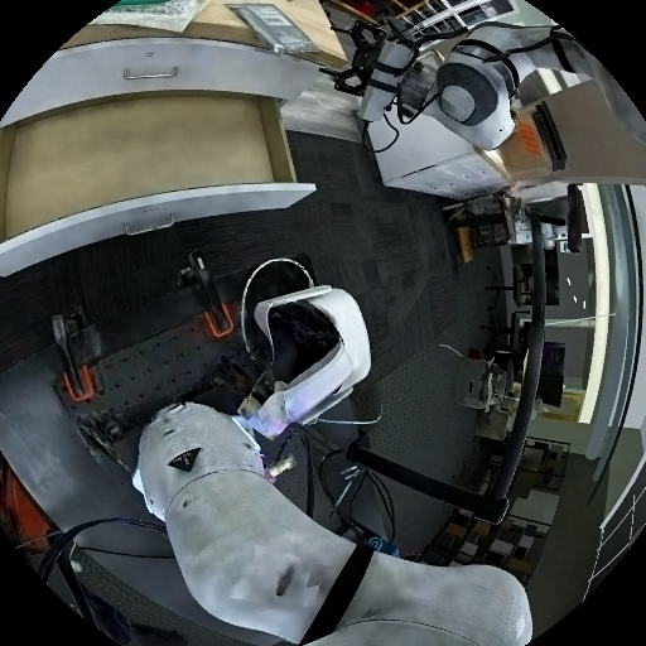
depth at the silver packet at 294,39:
28.7 cm
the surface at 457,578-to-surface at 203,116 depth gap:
39.4 cm
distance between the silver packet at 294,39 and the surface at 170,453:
67.6 cm
